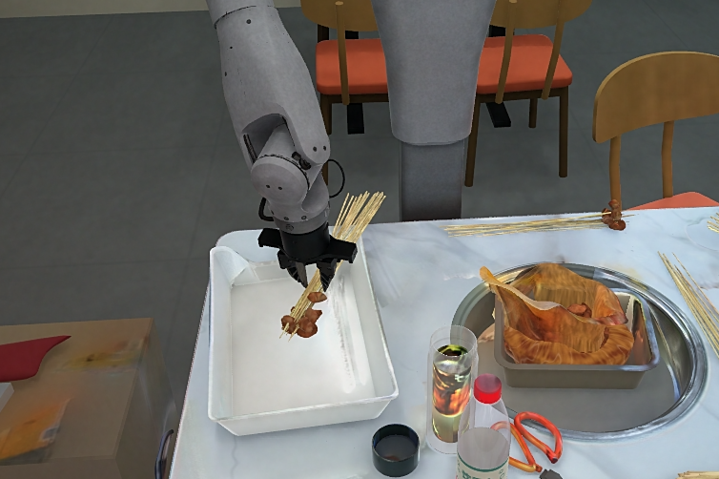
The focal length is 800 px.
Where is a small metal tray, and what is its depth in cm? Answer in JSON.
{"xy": [638, 326], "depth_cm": 132.8}
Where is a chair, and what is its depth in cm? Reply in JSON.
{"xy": [687, 89], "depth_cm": 203.0}
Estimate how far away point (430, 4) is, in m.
1.318
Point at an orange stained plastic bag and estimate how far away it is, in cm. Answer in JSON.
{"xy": [527, 337], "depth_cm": 129.9}
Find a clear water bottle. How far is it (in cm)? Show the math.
Pixel: (483, 447)
Edge pixels: (456, 451), (509, 454)
Size in pixels = √((509 − 456)² + (454 − 451)²) = 53 px
True size ≈ 6.1 cm
Depth = focal length × true size ÷ size in pixels = 800 × 6.1 ÷ 53 = 92.1 cm
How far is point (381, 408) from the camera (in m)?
1.112
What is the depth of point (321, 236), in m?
1.082
